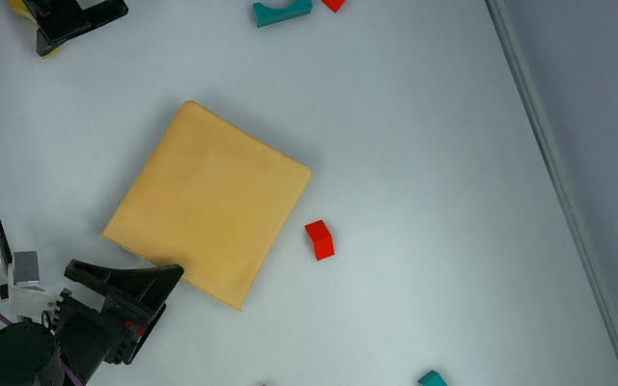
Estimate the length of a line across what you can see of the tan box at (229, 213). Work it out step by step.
Actual span: about 17.6 cm
Edge pixels: (144, 166), (276, 239)
Apparent span = sqrt((276 - 144)^2 + (239 - 166)^2) = 151 px
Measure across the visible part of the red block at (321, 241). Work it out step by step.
Actual span: about 4.9 cm
Edge pixels: (314, 222), (327, 257)
Apparent span = sqrt((327 - 314)^2 + (257 - 222)^2) = 37 px
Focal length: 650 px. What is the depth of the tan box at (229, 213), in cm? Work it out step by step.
Depth = focal length * actual span / apparent span = 650 * 17.6 / 151 = 75.8 cm
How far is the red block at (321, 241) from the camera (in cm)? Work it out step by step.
Depth = focal length * actual span / apparent span = 650 * 4.9 / 37 = 86.1 cm
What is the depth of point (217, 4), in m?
0.856
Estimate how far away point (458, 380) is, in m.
0.843
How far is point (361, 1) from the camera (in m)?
0.885
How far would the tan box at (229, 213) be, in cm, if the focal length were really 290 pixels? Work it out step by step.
Depth = focal length * actual span / apparent span = 290 * 17.6 / 151 = 33.8 cm
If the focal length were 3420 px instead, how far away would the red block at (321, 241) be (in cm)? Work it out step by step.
Depth = focal length * actual span / apparent span = 3420 * 4.9 / 37 = 452.9 cm
